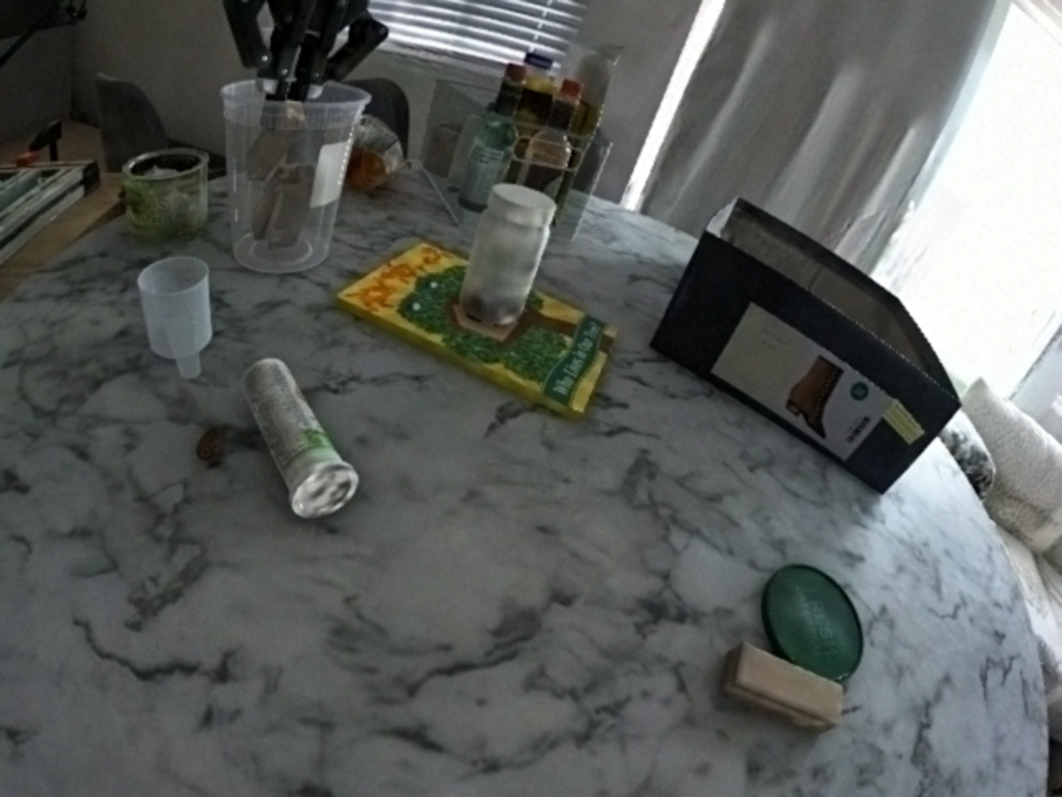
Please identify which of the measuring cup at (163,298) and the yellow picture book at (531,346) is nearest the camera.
measuring cup
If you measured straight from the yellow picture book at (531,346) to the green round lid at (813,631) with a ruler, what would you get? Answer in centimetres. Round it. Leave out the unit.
27
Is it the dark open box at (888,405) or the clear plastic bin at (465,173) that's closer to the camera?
dark open box
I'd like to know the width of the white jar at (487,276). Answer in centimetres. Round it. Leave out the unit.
5
